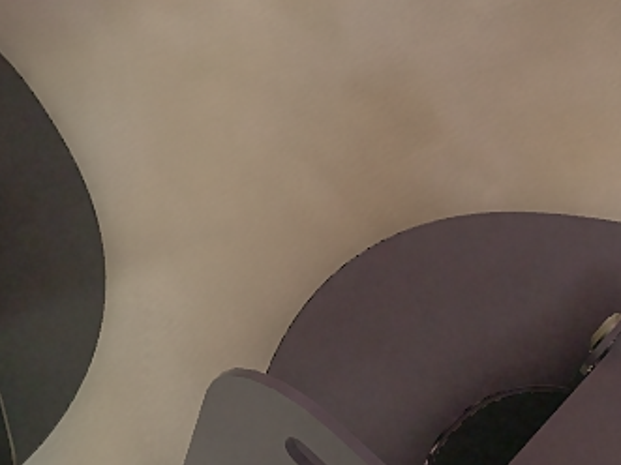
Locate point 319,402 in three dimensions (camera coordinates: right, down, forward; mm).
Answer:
(1, 24, 216)

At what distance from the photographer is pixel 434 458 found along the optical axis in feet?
0.676

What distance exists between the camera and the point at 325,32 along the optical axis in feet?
0.748

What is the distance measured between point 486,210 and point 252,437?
0.097 meters

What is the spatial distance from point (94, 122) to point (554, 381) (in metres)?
0.077

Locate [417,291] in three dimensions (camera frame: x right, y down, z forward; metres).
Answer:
(0.015, 0.008, 0.218)

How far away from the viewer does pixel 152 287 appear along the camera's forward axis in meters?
0.224

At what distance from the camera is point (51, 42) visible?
0.233m

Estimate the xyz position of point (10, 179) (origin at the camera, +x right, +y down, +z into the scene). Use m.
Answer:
(-0.044, -0.008, 0.228)

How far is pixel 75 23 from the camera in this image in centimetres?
23.3

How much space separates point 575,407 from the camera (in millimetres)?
193

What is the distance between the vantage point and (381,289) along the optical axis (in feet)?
0.716

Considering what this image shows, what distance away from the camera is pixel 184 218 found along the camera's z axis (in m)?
0.225

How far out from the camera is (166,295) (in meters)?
0.224
